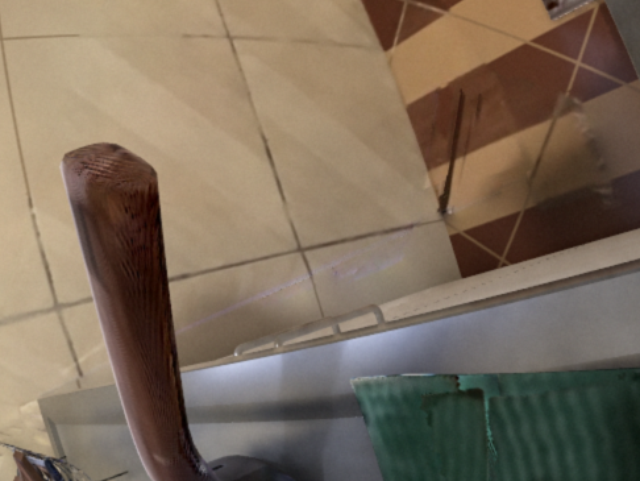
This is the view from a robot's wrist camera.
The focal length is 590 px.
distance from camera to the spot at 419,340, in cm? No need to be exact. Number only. 22
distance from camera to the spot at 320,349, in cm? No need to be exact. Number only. 26
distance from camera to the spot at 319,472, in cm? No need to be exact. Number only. 29
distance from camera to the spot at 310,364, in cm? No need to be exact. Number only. 27
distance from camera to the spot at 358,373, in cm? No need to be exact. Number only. 24
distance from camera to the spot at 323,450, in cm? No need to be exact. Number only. 28
